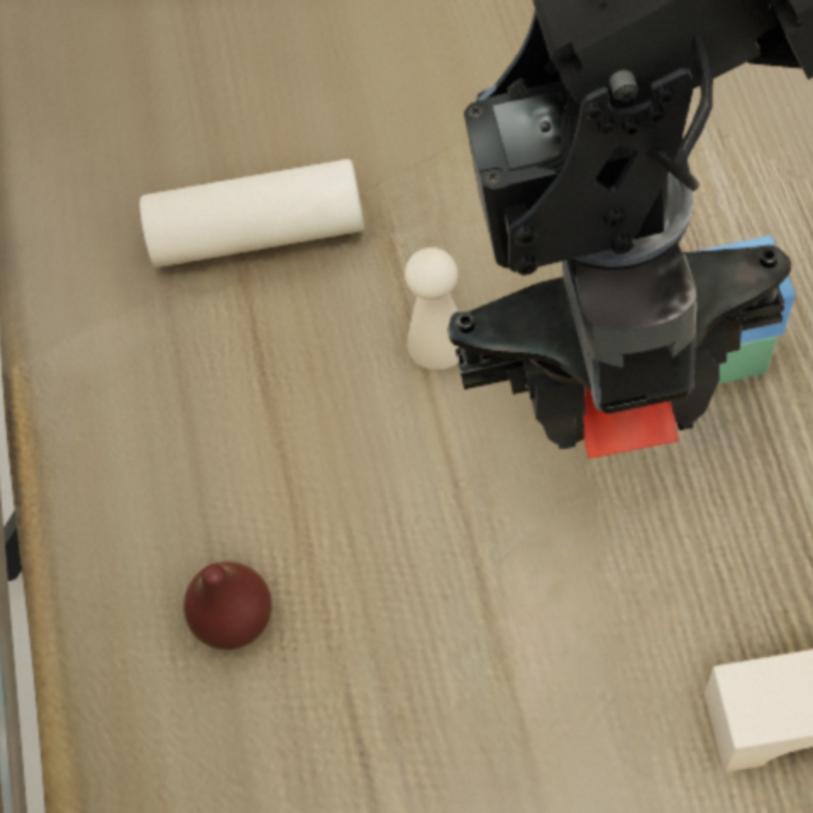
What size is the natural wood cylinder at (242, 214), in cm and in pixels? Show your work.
Physical size ≈ 9.0 cm
Endpoints: (144, 232), (359, 194)
Size in the image = √((359 − 144)² + (232 − 194)²) = 218 px
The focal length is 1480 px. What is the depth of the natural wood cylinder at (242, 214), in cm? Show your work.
Depth = focal length × physical size ÷ size in the image = 1480 × 9.0 ÷ 218 = 61.1 cm
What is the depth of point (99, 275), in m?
0.634
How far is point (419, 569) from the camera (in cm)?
56.0
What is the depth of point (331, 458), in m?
0.585
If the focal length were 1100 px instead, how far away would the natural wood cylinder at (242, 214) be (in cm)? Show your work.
Depth = focal length × physical size ÷ size in the image = 1100 × 9.0 ÷ 218 = 45.4 cm
